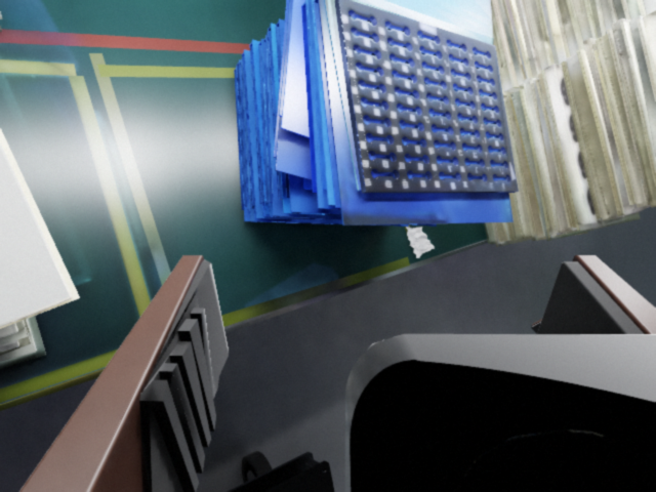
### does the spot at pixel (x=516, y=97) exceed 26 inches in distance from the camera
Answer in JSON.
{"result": true}

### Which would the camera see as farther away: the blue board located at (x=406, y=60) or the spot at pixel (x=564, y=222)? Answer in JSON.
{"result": "spot at pixel (x=564, y=222)"}

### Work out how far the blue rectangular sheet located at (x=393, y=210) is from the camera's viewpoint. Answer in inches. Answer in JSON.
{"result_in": 20.7}

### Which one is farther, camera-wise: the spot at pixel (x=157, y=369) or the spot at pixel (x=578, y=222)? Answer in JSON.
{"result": "spot at pixel (x=578, y=222)"}

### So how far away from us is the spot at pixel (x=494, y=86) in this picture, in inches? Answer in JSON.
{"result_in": 26.2}

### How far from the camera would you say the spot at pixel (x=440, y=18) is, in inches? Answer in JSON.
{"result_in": 24.4}

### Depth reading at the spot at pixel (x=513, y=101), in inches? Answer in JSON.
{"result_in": 37.1}

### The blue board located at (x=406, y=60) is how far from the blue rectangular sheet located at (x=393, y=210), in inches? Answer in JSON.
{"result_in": 8.2}

